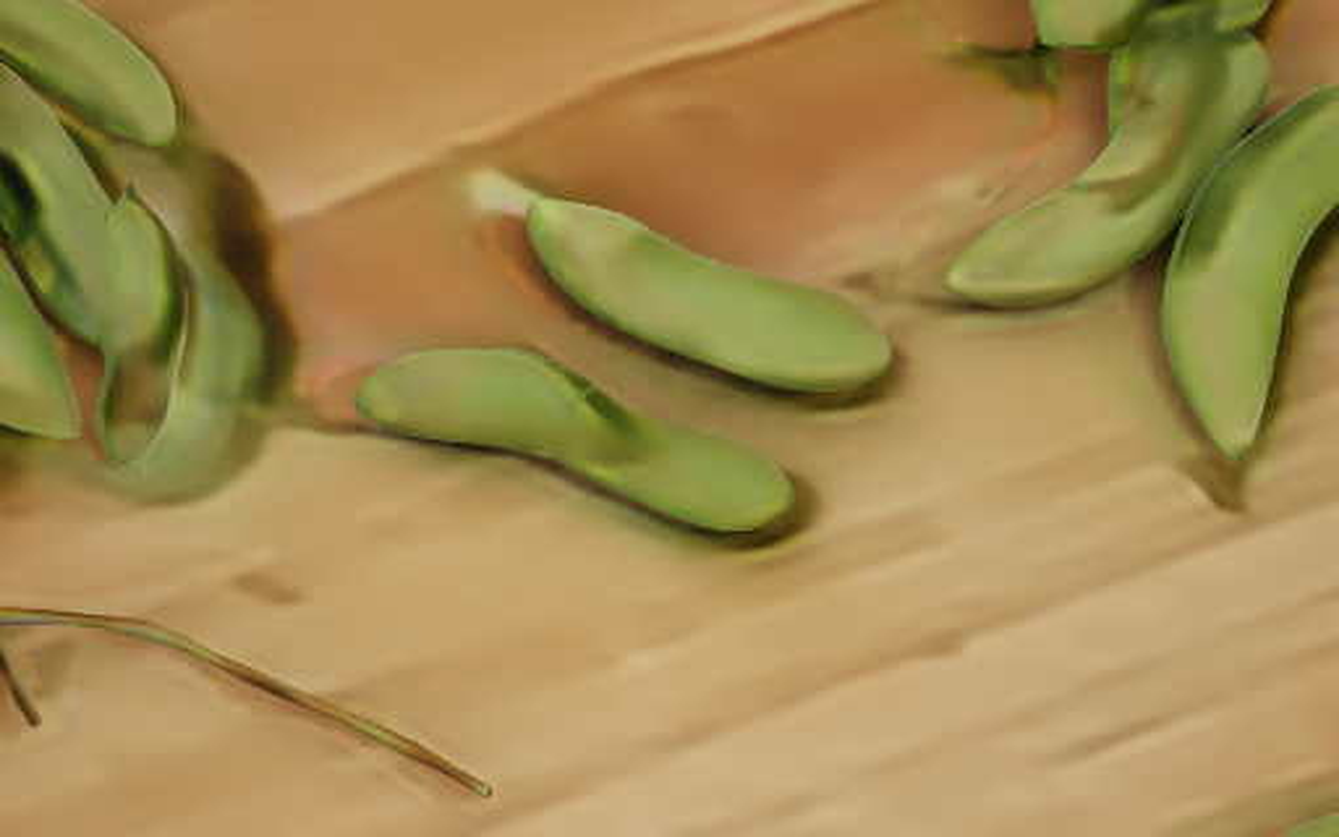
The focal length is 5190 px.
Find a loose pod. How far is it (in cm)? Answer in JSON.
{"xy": [668, 289], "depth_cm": 58.4}
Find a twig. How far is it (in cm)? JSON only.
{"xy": [58, 618], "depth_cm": 56.6}
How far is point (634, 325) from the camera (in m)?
0.585
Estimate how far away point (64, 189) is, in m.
0.595
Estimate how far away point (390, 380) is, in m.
0.579
